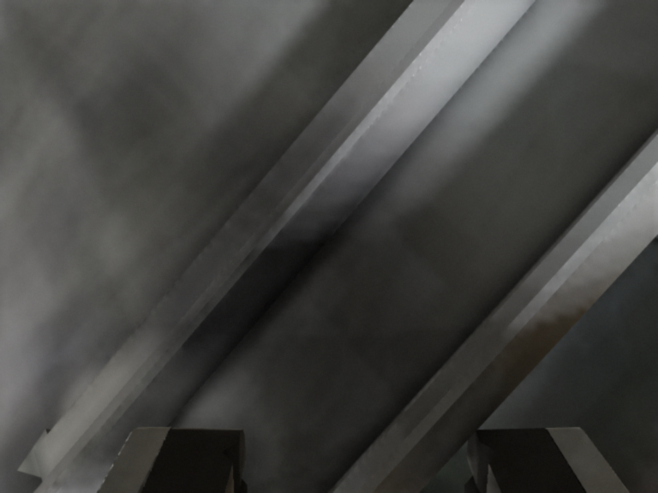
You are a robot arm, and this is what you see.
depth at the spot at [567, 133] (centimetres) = 9.1
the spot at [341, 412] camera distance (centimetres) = 9.4
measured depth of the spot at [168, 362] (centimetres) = 10.5
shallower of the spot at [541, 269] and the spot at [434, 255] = spot at [541, 269]
